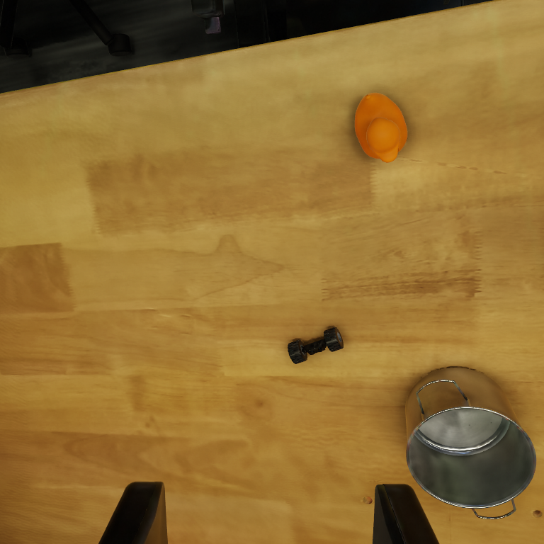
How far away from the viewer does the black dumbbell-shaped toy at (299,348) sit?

41.1 centimetres

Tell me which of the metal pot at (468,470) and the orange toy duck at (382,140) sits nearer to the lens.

the orange toy duck

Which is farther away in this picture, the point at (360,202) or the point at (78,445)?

the point at (78,445)

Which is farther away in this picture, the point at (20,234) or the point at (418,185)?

the point at (20,234)

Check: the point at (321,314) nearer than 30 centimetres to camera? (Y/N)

N

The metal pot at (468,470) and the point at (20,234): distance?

49.5 centimetres

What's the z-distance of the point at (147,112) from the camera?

39.7 centimetres

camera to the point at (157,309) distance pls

45.6 centimetres

